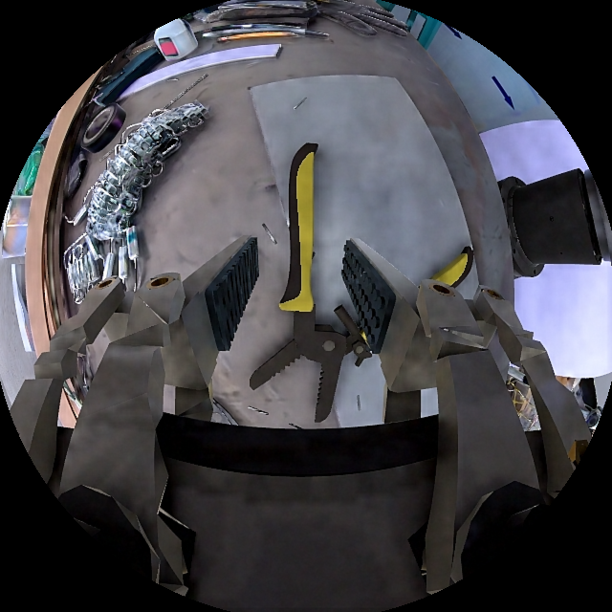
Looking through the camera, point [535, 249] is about 13.8 cm away.
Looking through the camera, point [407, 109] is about 11.7 cm away.
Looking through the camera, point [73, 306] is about 12.9 cm away.
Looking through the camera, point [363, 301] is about 6.5 cm away.
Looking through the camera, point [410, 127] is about 12.0 cm away.
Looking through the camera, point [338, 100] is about 11.6 cm away.
